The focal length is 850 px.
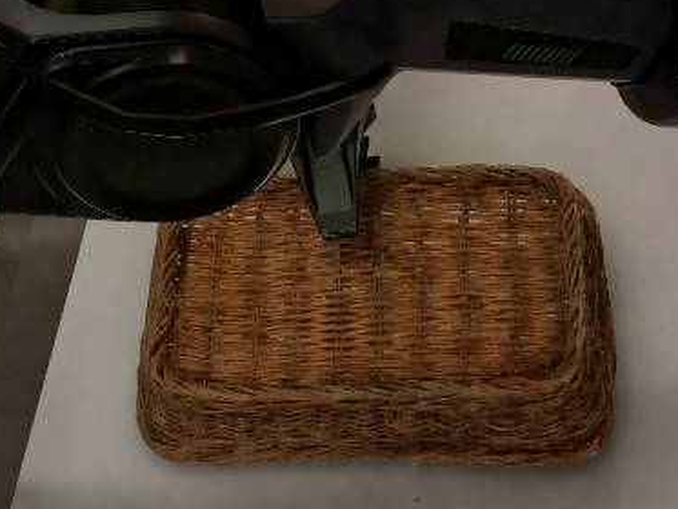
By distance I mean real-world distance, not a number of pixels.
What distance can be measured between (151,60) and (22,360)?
78.9 cm

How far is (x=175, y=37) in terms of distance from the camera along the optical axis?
0.175 meters

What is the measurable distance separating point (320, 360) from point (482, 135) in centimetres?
26.8

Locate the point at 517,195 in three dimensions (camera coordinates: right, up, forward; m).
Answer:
(0.107, 0.035, 0.520)

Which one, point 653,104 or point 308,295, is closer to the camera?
point 653,104

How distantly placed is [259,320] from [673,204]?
314 mm

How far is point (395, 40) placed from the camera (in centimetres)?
21.6

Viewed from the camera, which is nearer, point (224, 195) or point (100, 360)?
point (224, 195)

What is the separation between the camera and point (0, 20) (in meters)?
0.174

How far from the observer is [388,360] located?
48.8 cm

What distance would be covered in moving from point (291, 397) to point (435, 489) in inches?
4.22

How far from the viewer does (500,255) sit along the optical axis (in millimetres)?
508

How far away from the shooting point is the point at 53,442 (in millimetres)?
541

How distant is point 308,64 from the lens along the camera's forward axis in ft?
0.651

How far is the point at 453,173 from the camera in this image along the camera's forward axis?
519 mm

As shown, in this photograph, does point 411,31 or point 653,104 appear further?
point 653,104

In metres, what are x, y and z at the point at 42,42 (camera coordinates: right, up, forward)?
(-0.059, 0.042, 0.169)
